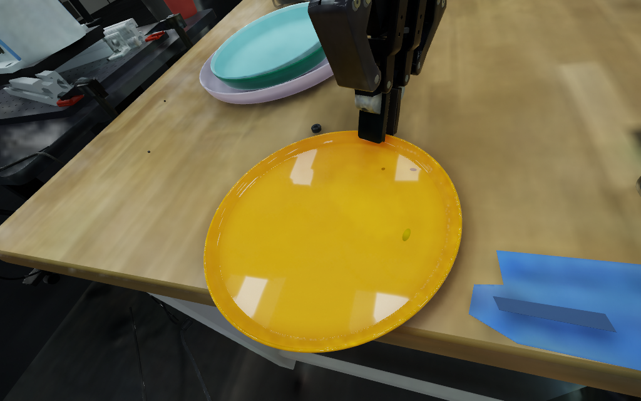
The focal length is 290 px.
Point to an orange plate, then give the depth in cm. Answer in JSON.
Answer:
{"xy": [321, 269], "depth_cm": 18.0}

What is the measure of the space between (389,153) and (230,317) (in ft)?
0.535

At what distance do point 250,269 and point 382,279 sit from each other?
0.289ft

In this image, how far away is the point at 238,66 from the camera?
1.378 ft

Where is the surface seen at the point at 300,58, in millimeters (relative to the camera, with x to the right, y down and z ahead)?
(-24, -168, 340)

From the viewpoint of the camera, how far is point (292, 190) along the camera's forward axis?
23.2cm

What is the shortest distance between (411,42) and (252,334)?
21.0cm

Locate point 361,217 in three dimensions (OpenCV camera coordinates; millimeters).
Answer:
(28, 12, 197)

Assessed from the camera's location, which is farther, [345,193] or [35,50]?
[35,50]

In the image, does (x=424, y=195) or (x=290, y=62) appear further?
(x=290, y=62)

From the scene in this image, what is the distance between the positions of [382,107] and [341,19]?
0.249ft

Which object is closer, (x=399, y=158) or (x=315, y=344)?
(x=315, y=344)

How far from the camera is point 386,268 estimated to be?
0.554ft

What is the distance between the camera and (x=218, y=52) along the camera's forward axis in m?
0.429

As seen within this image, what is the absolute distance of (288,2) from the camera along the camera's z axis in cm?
52.4

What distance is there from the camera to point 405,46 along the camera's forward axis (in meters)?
0.199

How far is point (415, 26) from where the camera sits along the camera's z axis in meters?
0.190

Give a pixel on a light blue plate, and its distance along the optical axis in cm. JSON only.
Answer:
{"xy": [248, 48], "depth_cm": 44.8}

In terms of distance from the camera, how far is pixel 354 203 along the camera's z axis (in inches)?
8.12

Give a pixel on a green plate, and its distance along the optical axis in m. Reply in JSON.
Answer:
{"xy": [276, 79], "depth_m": 0.349}
